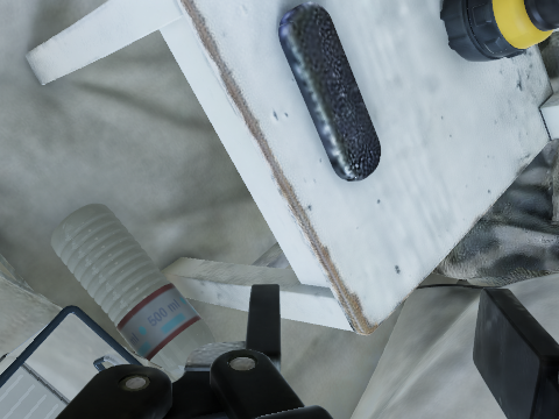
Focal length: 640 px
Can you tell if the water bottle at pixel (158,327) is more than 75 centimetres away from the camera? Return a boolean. False
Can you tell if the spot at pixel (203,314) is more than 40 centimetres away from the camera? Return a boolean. True
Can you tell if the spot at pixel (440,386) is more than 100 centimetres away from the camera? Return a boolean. False
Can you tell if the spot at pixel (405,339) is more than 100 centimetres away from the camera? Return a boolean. False
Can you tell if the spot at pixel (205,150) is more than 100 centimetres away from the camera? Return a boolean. False
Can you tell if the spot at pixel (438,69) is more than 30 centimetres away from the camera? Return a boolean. True
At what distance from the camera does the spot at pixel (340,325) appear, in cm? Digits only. 44.2
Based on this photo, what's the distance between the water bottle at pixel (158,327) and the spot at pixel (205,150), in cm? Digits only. 19.6
